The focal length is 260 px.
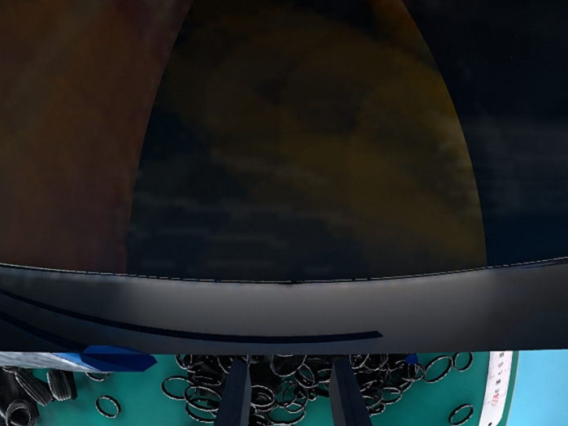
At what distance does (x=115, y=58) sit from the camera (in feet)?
0.358

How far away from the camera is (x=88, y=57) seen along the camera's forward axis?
0.283 ft

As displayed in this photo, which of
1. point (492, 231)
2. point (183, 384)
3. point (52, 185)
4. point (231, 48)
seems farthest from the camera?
point (231, 48)

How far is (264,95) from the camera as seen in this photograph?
16.6 centimetres

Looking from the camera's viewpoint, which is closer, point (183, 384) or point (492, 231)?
point (492, 231)

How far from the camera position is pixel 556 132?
0.075 m

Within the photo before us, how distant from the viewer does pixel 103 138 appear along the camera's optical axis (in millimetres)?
112

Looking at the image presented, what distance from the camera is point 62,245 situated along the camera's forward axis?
0.083 m

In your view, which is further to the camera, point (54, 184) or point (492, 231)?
point (492, 231)

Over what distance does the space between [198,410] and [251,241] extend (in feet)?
0.480

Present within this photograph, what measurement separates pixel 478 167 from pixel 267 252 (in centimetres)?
16.2

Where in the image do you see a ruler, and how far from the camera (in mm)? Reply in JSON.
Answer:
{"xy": [501, 359], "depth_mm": 154}

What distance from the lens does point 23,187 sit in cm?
6.1

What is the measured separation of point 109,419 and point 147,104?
10.82 inches

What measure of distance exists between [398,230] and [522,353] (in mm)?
1516

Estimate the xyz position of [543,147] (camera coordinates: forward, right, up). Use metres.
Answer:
(0.087, 0.143, 0.038)

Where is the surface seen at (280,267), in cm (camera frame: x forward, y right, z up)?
(13.8, -0.2, -3.0)

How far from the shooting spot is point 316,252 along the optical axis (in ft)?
0.461
